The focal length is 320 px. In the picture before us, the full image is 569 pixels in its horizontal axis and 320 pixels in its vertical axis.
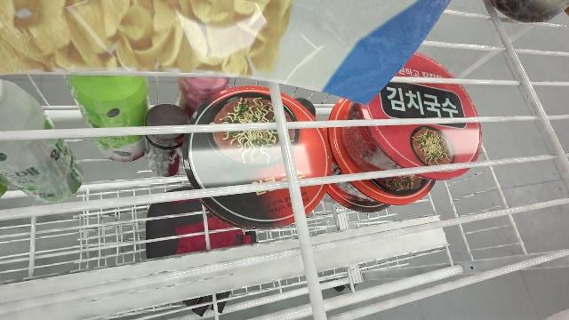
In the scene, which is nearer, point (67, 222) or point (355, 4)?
point (355, 4)

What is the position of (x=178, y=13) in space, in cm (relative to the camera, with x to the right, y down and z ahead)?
(-3.0, -4.1, 9.1)

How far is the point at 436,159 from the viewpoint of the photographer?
238 millimetres

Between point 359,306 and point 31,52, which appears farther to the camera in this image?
point 359,306

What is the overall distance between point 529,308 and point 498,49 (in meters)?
1.064

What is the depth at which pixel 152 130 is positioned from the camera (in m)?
0.109

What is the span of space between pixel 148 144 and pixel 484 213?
26.6 centimetres

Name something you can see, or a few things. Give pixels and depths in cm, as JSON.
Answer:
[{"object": "snack rack", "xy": [539, 260], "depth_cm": 14.6}]

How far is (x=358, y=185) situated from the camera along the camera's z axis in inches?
11.31

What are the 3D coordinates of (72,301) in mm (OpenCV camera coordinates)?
(-191, 128, 291)

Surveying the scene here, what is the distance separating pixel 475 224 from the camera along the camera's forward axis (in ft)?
3.231

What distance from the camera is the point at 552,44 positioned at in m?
1.543

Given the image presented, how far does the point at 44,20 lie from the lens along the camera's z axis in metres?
0.083

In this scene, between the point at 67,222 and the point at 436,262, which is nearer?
the point at 67,222

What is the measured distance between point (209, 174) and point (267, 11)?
0.165 meters

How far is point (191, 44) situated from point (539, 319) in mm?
1239

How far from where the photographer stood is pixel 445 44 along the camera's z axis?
0.597 ft

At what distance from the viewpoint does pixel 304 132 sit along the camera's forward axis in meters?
0.287
